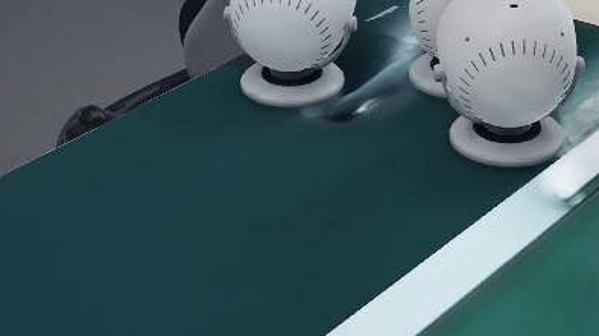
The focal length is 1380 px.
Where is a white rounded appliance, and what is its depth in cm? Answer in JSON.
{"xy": [511, 25], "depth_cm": 110.3}
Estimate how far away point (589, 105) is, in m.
1.226
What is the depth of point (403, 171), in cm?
114.0
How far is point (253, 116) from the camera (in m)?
1.239
